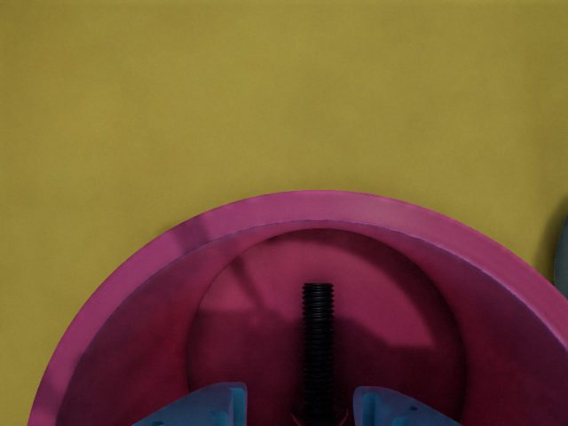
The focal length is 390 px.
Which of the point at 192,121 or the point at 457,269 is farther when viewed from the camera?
the point at 192,121

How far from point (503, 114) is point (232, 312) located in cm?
9.0

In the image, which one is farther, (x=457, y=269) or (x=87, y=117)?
(x=87, y=117)

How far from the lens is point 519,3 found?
10.6cm

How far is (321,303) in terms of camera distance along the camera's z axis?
0.09 m

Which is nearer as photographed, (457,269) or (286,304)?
(457,269)

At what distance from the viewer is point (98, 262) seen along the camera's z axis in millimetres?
114

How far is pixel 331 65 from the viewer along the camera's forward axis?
110 mm

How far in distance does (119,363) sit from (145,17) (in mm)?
99

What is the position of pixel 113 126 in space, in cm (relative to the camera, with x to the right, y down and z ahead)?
(-5.1, -2.6, 11.6)

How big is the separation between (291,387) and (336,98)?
79mm

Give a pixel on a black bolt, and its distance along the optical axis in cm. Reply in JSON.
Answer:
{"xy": [319, 338], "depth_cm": 9.3}

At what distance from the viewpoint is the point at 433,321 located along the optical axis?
0.325 feet

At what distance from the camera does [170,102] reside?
115 mm

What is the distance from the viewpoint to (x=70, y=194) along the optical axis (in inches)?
4.59

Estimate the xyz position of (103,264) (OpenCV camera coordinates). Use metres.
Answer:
(-0.053, 0.015, 0.114)

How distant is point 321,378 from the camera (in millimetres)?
91

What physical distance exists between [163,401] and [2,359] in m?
0.06
